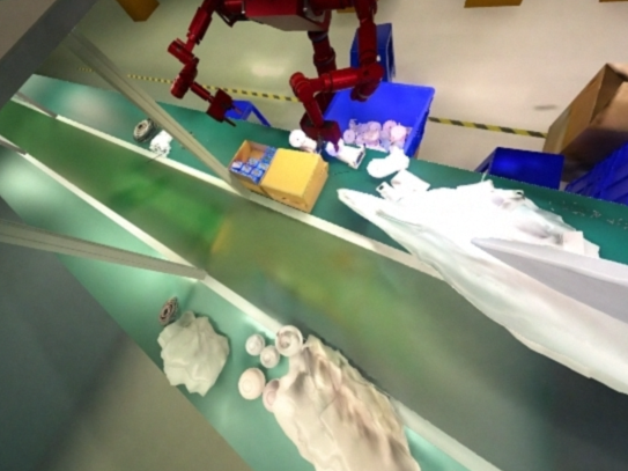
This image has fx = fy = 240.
Who is nearer to the camera, the point at (x=201, y=219) or the point at (x=584, y=170)?
=> the point at (x=201, y=219)
Who's farther from the camera here, the point at (x=502, y=339) or the closed cardboard box at (x=287, y=174)?
=> the closed cardboard box at (x=287, y=174)
How far is the point at (x=470, y=372) from where the picture was taken? Use cm.
=> approx. 77.6 centimeters
What's the spatial distance between the closed cardboard box at (x=287, y=174) and the point at (x=184, y=201)? Use cm.
=> approx. 70.8 centimeters
How far into the scene is the point at (x=573, y=410), counting from the camera? Use cm.
=> approx. 70.5 centimeters
What is the depth value of the point at (x=184, y=201)? Use cm.
=> approx. 128.7 centimeters
Say the depth of the point at (x=507, y=335). Use cm.
=> approx. 78.0 centimeters
what is distance between the point at (x=507, y=335) and the point at (x=584, y=170)
Use cm.
=> approx. 130.3 centimeters
